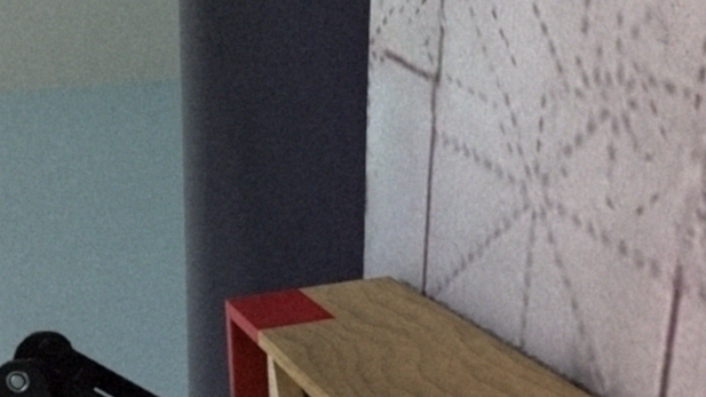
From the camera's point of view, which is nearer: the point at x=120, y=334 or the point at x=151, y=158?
The point at x=120, y=334
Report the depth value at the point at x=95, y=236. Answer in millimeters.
Approximately 1621 mm
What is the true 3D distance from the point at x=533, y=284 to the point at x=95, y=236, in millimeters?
Approximately 1416 mm
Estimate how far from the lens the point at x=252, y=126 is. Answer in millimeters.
Approximately 462 mm
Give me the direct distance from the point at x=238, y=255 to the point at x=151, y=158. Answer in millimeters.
Approximately 1498 mm
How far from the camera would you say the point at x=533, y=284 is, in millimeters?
Approximately 268 mm
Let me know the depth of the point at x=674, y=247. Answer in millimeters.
Approximately 219 mm
